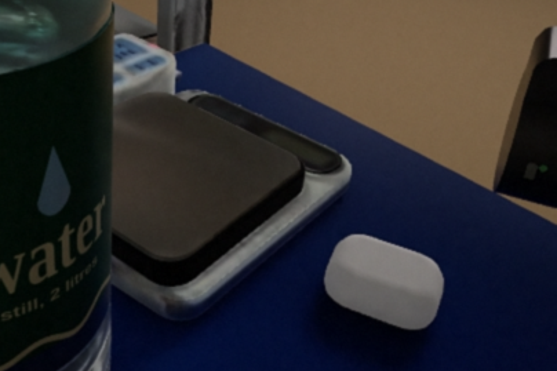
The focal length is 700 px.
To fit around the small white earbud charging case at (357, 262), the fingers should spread 58mm.
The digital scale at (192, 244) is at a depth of 360mm.
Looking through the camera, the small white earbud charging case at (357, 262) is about 374mm away.
